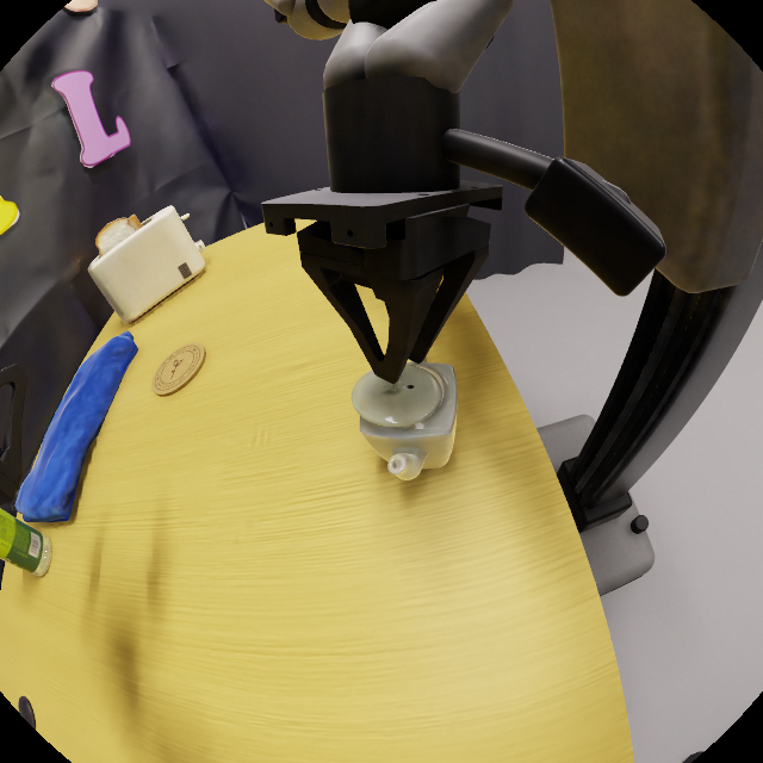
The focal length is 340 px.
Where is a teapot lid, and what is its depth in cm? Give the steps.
Pixel: (377, 392)
Endpoints: (352, 404), (442, 389)
Size in the image = sqrt((442 - 352)^2 + (404 - 389)^2) = 91 px
Actual size: about 5.6 cm
Depth = focal length * actual size / size in the image = 340 * 5.6 / 91 = 20.9 cm
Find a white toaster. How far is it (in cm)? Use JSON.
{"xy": [135, 260], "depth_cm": 51.8}
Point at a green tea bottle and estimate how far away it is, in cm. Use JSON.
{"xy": [39, 557], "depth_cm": 23.2}
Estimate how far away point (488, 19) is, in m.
0.071
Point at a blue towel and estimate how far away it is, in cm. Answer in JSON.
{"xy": [54, 484], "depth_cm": 28.3}
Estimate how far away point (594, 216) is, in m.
0.072
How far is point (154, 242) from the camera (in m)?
0.527
